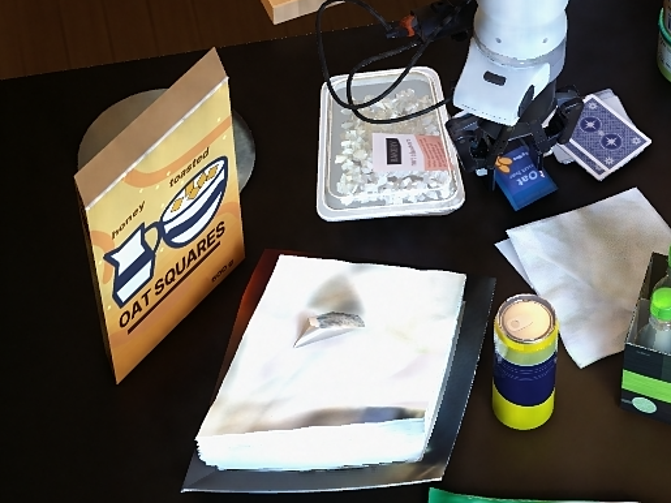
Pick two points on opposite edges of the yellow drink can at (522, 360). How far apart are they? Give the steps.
Actual size ≈ 5.7 cm
Opposite edges: (494, 360), (556, 362)
Size in pixels = √((556 − 494)² + (362 − 360)²) = 62 px
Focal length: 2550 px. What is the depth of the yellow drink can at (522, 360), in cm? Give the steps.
Distance from the camera = focal length × actual size / size in pixels = 2550 × 5.7 / 62 = 234.4 cm
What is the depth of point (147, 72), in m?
2.677
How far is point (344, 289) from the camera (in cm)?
240.4
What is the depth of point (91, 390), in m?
2.430
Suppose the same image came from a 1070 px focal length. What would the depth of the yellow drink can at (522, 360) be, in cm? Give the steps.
Distance from the camera = focal length × actual size / size in pixels = 1070 × 5.7 / 62 = 98.4 cm
